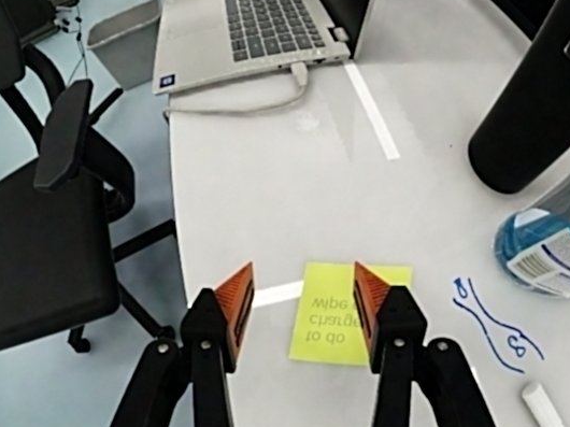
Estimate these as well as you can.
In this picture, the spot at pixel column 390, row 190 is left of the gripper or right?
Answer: right
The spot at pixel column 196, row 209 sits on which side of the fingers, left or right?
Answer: left
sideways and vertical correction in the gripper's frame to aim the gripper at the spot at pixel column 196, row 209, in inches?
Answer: left: 3.6; up: 0.9
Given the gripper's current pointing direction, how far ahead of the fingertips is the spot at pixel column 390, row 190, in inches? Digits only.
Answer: 3.3
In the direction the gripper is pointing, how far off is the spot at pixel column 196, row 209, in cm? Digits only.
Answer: 7.2
